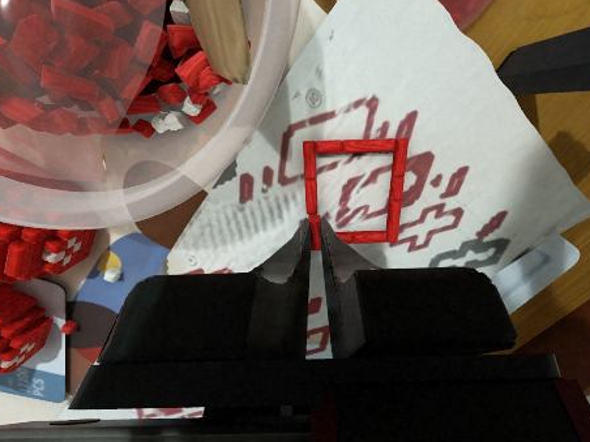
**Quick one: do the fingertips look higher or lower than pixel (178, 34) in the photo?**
lower

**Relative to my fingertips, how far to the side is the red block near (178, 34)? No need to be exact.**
left: 6 centimetres

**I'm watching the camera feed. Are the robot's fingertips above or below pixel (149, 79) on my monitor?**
below

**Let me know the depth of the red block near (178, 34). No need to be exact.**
10 centimetres

